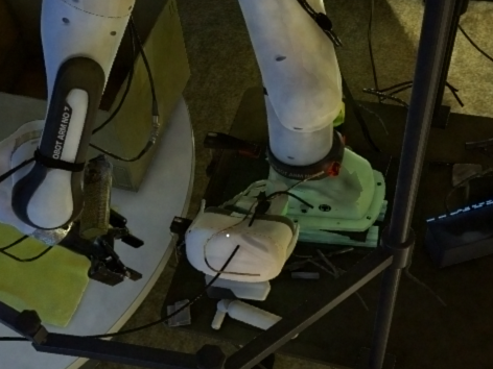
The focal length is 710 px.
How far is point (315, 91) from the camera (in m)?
1.006
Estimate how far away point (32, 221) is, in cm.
98.1
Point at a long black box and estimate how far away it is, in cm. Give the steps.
Location: (489, 235)
Opposite edges: (462, 213), (474, 258)
Span in the image = √((474 − 462)² + (258 − 213)²) = 47 px
True span ≈ 8.5 cm
Distance from the camera = focal length × true span ÷ span in the image = 710 × 8.5 ÷ 47 = 128.4 cm
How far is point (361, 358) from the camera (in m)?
1.225
